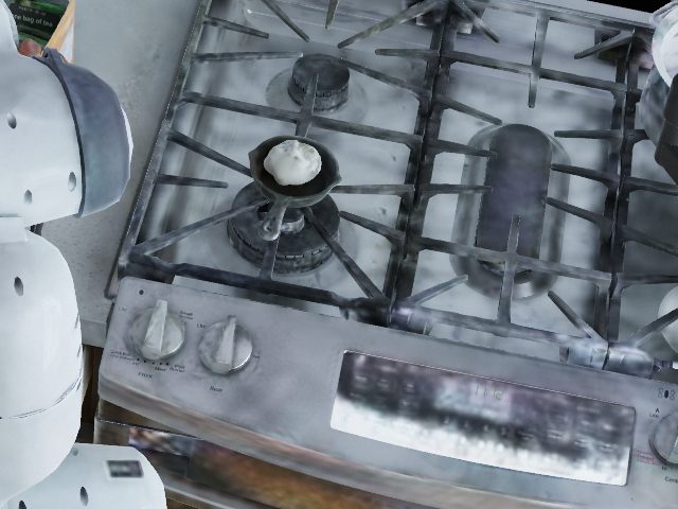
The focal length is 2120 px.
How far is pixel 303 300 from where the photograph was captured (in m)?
2.20

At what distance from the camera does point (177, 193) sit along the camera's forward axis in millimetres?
2250

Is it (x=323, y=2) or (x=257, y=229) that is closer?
(x=257, y=229)

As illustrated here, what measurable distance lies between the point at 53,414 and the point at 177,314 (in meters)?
0.59

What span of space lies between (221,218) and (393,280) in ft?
0.61

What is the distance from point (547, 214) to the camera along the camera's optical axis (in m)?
2.32

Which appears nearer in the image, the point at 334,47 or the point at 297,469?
the point at 297,469

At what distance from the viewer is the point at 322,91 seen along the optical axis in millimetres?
2366

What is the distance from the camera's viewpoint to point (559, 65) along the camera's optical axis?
2487mm

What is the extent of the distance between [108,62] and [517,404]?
2.092 ft

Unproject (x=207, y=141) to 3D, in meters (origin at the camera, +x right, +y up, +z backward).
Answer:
(-0.146, 0.125, -2.338)

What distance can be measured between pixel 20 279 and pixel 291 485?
2.589 ft

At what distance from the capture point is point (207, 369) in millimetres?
2070

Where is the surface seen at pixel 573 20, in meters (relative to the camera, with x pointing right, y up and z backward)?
(0.272, 0.271, -2.454)

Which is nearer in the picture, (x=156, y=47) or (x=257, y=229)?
(x=257, y=229)

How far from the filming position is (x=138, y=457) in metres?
1.66

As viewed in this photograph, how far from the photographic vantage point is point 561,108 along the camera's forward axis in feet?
8.06

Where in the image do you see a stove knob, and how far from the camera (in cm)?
[235,341], 206.8 cm
